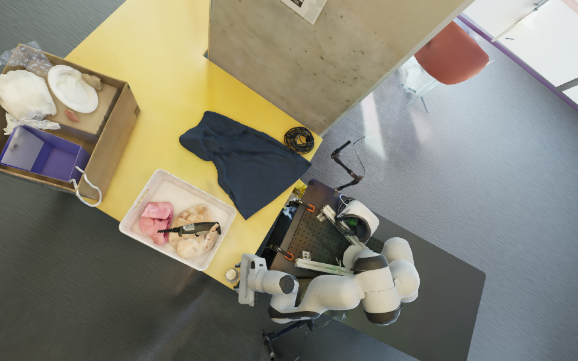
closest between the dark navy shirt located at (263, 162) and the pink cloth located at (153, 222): pink cloth
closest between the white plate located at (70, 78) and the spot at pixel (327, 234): white plate located at (70, 78)
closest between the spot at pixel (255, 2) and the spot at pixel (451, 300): spot at pixel (255, 2)
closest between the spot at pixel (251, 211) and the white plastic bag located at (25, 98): white plastic bag located at (25, 98)
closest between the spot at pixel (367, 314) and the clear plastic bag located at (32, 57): spot at pixel (367, 314)
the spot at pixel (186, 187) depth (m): 1.33
